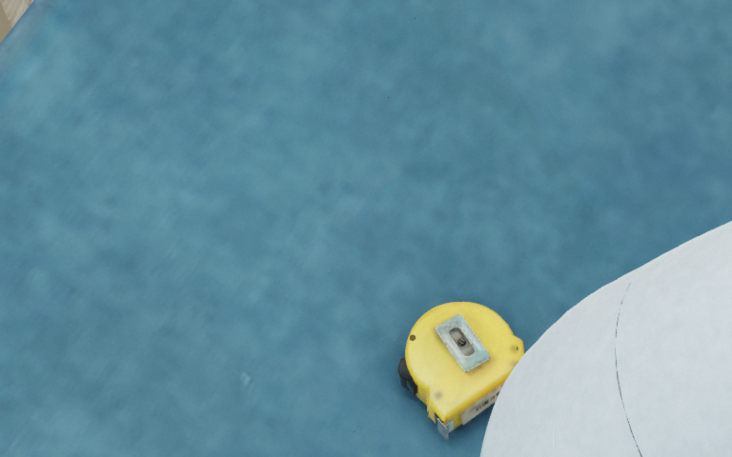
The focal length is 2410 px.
estimated depth of the yellow tape measure located at (437, 359) = 134.2 centimetres.
the surface at (701, 310) depth = 69.0 centimetres.
range to the surface at (422, 399) = 135.4 centimetres.
the surface at (422, 399)–the yellow tape measure located at (437, 359) distance = 2.7 centimetres.
the surface at (429, 408) vs the surface at (710, 271) farther = The surface at (429, 408).
the surface at (687, 329) observed depth = 69.1 centimetres.
